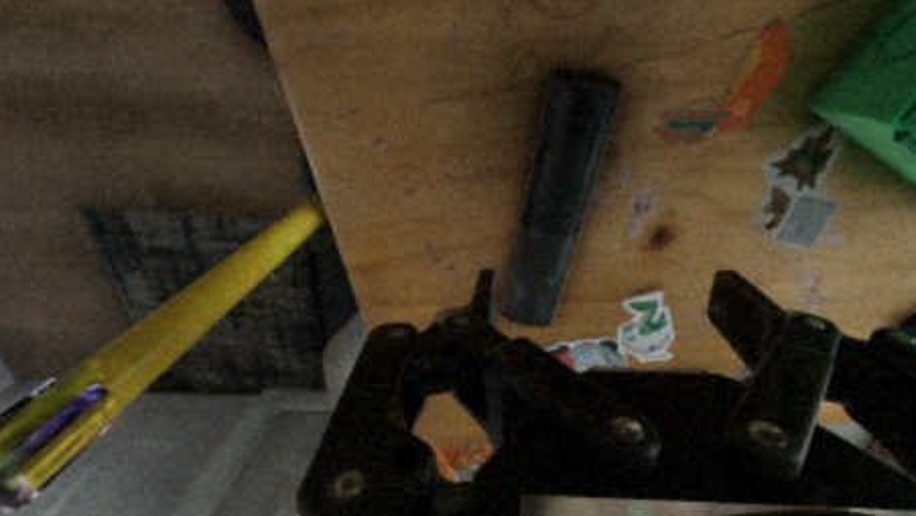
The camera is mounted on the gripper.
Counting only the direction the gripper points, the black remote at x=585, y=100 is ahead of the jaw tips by 5.3 cm.
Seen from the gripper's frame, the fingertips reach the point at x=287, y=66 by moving 15.6 cm to the left, 8.6 cm up and 6.3 cm forward.
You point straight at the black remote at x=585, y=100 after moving 0.4 cm to the left and 7.0 cm up.
